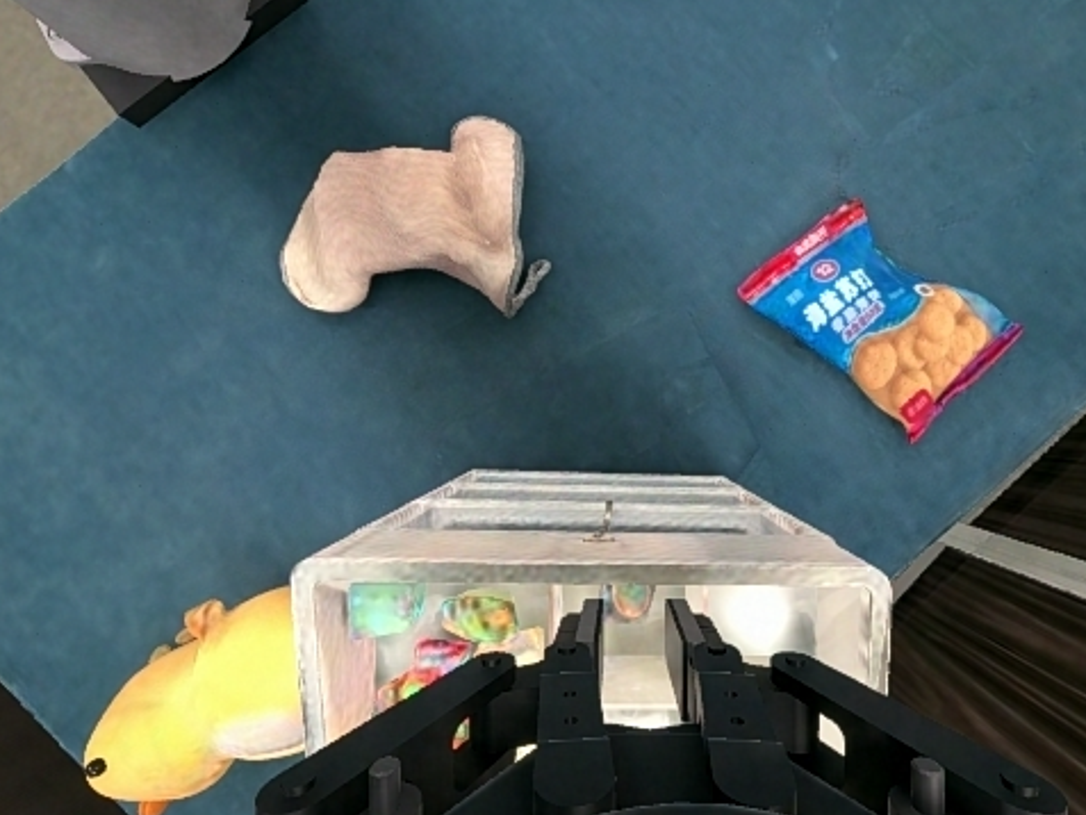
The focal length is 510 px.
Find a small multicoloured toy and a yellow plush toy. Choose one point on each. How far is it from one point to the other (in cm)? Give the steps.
Small multicoloured toy: at (490, 615), depth ≈ 19.9 cm
Yellow plush toy: at (247, 659), depth ≈ 33.6 cm
Difference across the image ≈ 20.8 cm
Depth difference = 33.6 - 19.9 = 13.7 cm
Straight-line distance = √(difference across the image² + depth difference²) = √(20.8² + 13.7²) = 24.9 cm
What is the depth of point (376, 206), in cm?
35.6
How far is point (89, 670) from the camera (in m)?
0.416
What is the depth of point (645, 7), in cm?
42.0
